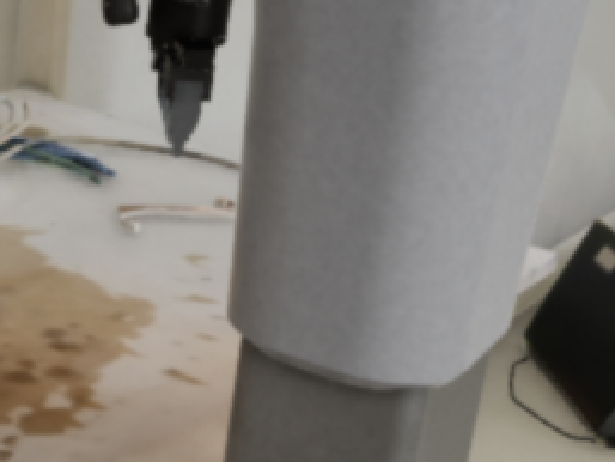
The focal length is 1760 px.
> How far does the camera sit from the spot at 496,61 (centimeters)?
78.1
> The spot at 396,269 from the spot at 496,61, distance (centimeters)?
10.5
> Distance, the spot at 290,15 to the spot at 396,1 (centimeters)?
5.2
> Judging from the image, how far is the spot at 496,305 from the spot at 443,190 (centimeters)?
10.4
